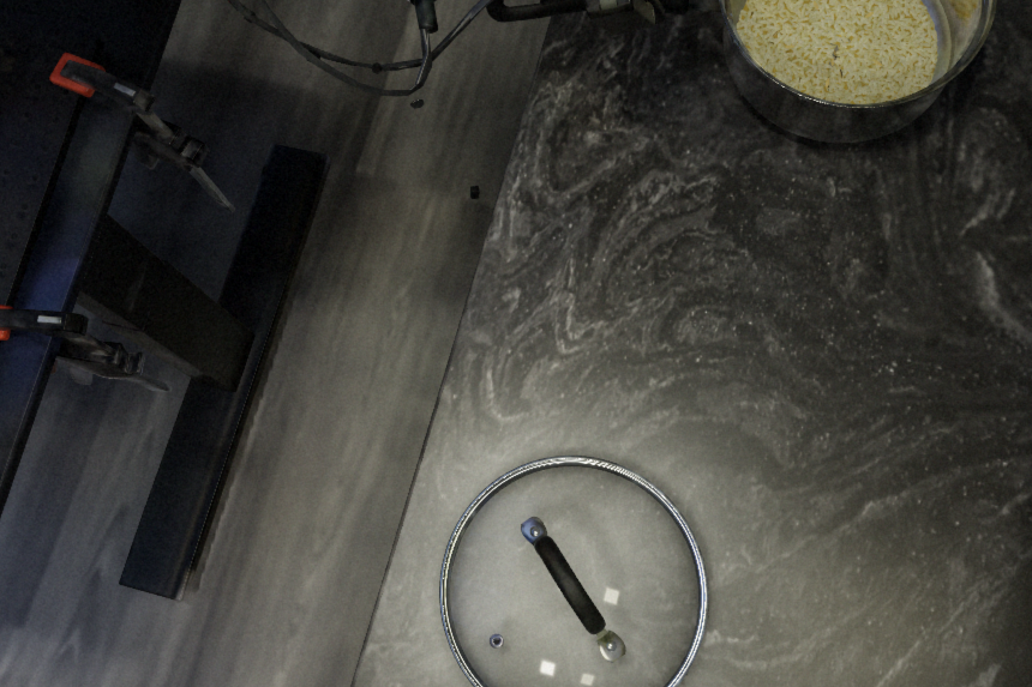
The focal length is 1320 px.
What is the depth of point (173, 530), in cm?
168.2
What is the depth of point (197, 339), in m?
1.56
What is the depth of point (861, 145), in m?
0.92
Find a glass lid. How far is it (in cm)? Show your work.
Position in the image: (567, 590)
Endpoints: (439, 595), (707, 595)
Apparent size = 707 − 439 = 268 px
Real size ≈ 16.7 cm
Distance from the camera = focal length × real size / apparent size = 1320 × 16.7 / 268 = 82.3 cm
